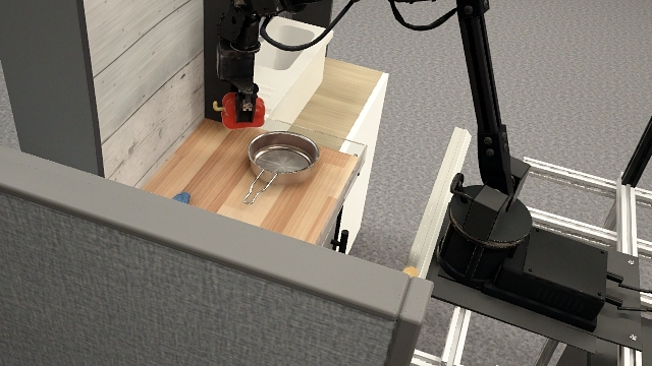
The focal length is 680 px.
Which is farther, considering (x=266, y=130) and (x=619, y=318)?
(x=266, y=130)

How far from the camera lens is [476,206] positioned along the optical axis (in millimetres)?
735

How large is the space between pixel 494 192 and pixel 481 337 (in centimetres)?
87.5

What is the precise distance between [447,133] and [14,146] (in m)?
1.283

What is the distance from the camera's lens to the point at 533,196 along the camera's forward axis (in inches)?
76.91

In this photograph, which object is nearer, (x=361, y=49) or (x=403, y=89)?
(x=403, y=89)

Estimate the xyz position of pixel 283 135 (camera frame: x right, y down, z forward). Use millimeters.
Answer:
(-62, -69, 990)

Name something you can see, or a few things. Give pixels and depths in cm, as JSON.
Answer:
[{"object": "silver metal pan", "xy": [272, 159], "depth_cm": 97.9}]

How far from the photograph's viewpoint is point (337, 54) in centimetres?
248.4

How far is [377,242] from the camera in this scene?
1739mm

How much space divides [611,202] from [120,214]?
5.747ft

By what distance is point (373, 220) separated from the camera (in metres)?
1.803

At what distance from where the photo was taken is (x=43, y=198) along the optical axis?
1.740 ft

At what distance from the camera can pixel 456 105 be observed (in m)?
2.298

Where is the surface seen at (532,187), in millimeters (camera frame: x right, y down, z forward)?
(604, 13, 1987)

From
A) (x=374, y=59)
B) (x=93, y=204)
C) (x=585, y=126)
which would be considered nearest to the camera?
(x=93, y=204)

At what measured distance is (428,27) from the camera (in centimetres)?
70.0

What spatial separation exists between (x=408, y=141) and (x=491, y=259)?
1.334 metres
